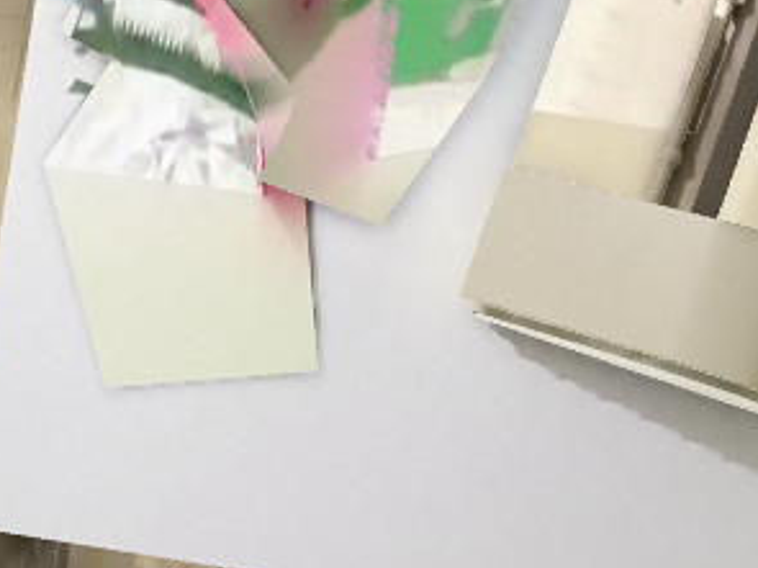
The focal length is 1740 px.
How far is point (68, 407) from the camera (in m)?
1.199
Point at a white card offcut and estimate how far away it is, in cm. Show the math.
Pixel: (168, 258)
Edge pixels: (43, 166), (274, 146)
Span in pixels = √((274 − 43)² + (166 − 146)²) = 232 px
True span ≈ 16.7 cm
Depth = focal length × true span ÷ span in pixels = 1740 × 16.7 ÷ 232 = 125.2 cm
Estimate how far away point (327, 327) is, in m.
1.157
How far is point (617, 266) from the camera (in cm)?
101.0
